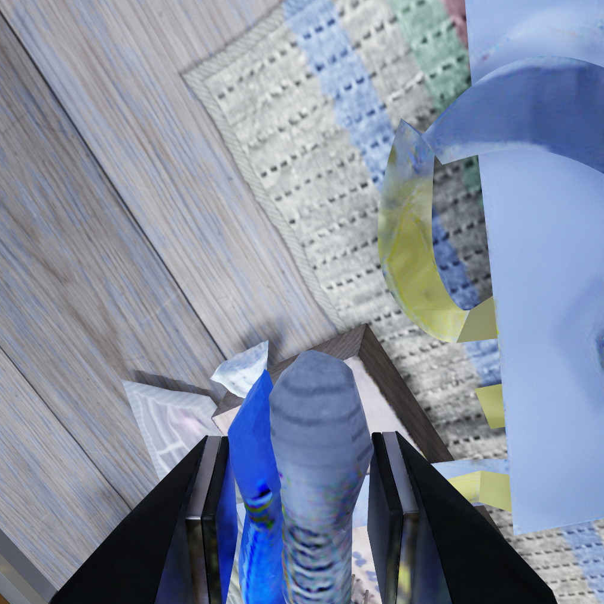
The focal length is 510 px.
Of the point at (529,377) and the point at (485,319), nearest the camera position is the point at (529,377).
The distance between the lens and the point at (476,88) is 0.12 m.
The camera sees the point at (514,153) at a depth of 0.13 m.
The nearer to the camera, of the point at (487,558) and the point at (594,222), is the point at (487,558).
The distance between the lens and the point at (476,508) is 0.21 m.
